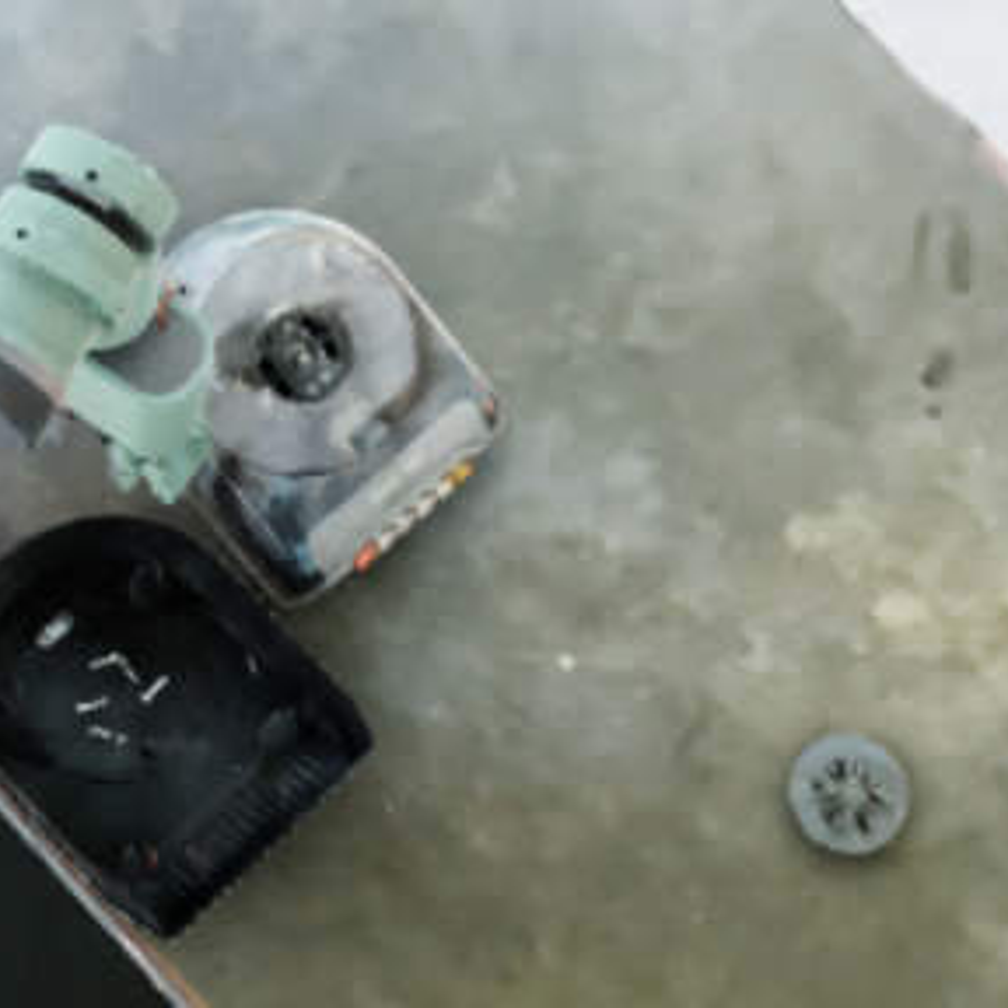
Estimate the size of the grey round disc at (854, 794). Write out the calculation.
Real size ≈ 5.8 cm
Edges: (791, 794), (910, 794)
Apparent size = 910 - 791 = 119 px
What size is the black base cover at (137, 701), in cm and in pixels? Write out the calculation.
Real size ≈ 18.7 cm
Edges: (1, 556), (273, 846)
Apparent size = sqrt((273 - 1)^2 + (846 - 556)^2) = 398 px
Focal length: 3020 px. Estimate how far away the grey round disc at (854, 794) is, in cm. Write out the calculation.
Distance from the camera = focal length * real size / apparent size = 3020 * 5.8 / 119 = 147.2 cm
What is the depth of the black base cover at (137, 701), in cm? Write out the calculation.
Distance from the camera = focal length * real size / apparent size = 3020 * 18.7 / 398 = 141.9 cm
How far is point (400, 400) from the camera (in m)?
1.43
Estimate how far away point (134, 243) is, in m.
1.06
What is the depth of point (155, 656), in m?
1.47
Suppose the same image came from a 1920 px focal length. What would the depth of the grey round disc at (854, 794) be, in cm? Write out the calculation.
Distance from the camera = focal length * real size / apparent size = 1920 * 5.8 / 119 = 93.6 cm
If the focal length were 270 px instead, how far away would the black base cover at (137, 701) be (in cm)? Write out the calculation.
Distance from the camera = focal length * real size / apparent size = 270 * 18.7 / 398 = 12.7 cm
